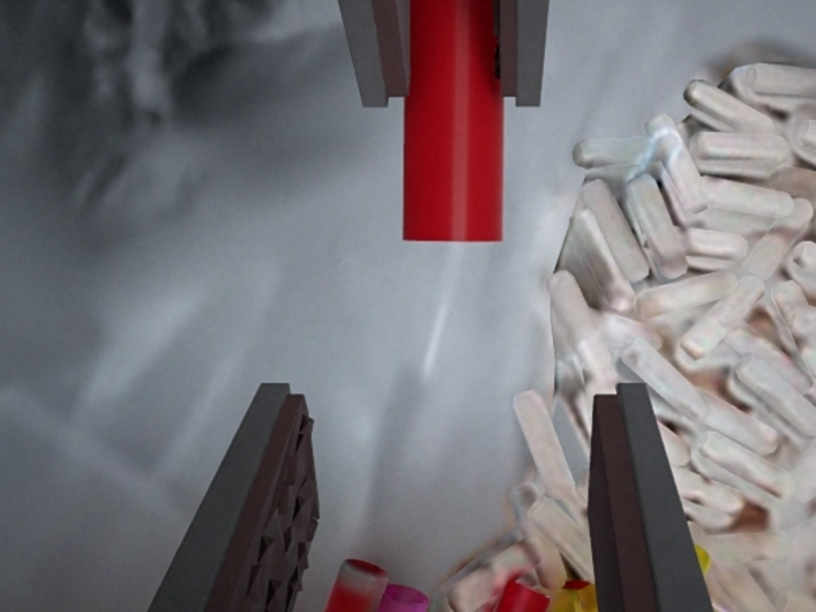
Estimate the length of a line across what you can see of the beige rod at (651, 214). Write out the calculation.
Physical span ≈ 3.3 cm
Endpoints: (636, 175), (677, 277)
Apparent span = √((677 − 636)² + (277 − 175)²) = 110 px
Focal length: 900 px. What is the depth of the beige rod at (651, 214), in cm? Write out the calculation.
Distance from the camera = focal length × physical span ÷ apparent span = 900 × 3.3 ÷ 110 = 27.0 cm
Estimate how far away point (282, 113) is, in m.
0.242
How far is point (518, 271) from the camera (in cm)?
26.8
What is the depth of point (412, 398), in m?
0.258
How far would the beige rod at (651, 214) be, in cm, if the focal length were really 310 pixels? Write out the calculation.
Distance from the camera = focal length × physical span ÷ apparent span = 310 × 3.3 ÷ 110 = 9.3 cm
